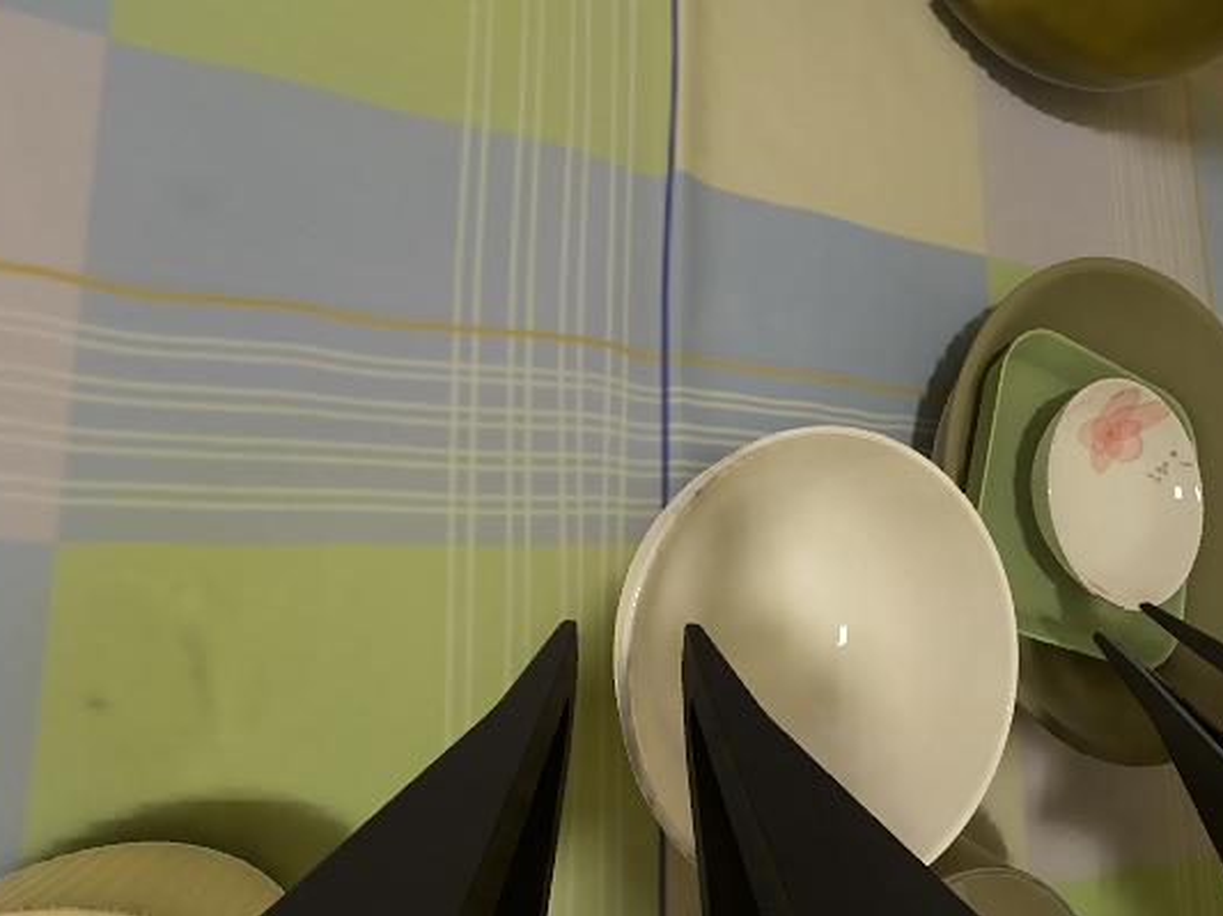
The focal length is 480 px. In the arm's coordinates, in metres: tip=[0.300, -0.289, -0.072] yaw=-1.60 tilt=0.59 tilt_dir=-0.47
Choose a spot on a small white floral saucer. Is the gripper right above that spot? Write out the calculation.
Small white floral saucer: at (1088, 478)
Where the gripper would land: (624, 636)
Offset right in the picture ≈ 0.239 m
Offset up in the picture ≈ 0.047 m
Picture right, in the arm's axes = (cos(yaw), sin(yaw)) = (cos(-1.60), sin(-1.60)) = (-0.029, -1.000)
Picture up, in the arm's axes = (-sin(yaw), cos(yaw)) = (1.000, -0.029)
Move = offset right × picture right + offset up × picture up = 0.239 × (-0.029, -1.000) + 0.047 × (1.000, -0.029) = (0.040, -0.240) m
Goal = tip + move = (0.300, -0.289) + (0.040, -0.240) = (0.340, -0.529) m
Distance to move = √(0.040² + (-0.240)²) = 0.243 m
Lined up (within 0.02 m)? 0.243 ≥ 0.02, so no
